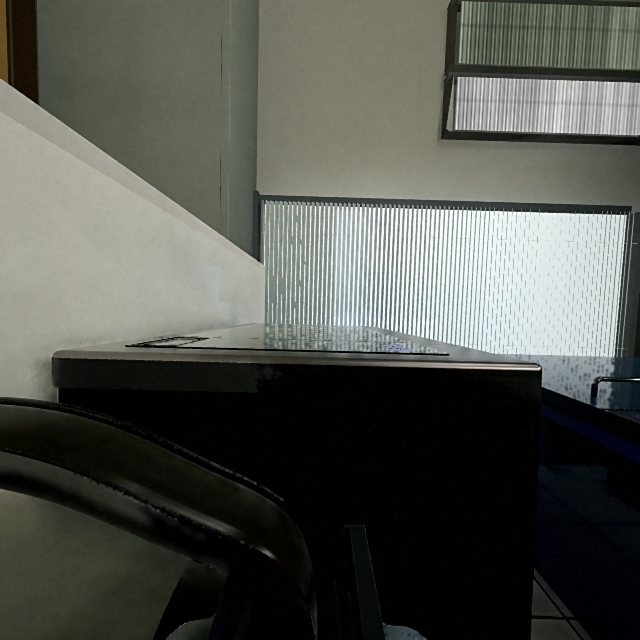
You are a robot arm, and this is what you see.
In camera coordinates, pixel (150,104) has a depth of 0.95 metres.
Of pixel (142,392) and pixel (522,211), the shallower in depth is pixel (142,392).
The 3D distance between pixel (312,45) and pixel (485,176) comes to 1.04 metres.
The photo places pixel (485,176) at a depth of 1.37 metres.
Between pixel (511,141) and pixel (361,98), the distance is 0.76 metres.
Straight-line distance, pixel (522,211) to pixel (142,392): 1.72 metres.
